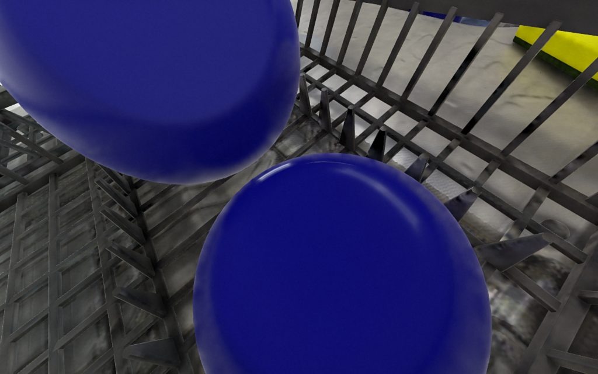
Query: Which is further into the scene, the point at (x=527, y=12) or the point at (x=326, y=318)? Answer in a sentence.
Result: The point at (x=527, y=12) is the more distant one.
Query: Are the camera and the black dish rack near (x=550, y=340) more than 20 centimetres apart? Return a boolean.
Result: false
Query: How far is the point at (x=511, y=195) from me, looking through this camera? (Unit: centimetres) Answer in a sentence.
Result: I'd estimate 14.1 centimetres.
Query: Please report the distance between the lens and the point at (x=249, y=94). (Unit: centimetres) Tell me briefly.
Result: Around 6.3 centimetres.
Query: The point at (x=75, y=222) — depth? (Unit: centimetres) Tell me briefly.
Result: 17.2 centimetres.
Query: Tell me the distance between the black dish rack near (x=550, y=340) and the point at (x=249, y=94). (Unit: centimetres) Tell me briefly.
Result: Looks like 13.3 centimetres.
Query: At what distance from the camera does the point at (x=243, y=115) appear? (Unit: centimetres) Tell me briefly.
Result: Around 6.6 centimetres.
